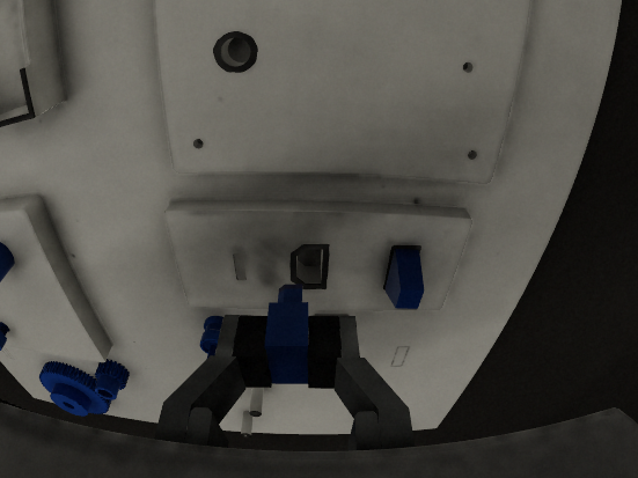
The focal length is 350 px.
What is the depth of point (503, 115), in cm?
9.7
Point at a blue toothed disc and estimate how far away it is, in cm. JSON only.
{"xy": [77, 402], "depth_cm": 20.5}
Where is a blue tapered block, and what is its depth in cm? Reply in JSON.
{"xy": [409, 289], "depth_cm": 12.3}
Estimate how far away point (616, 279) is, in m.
0.170
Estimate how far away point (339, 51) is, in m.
0.087
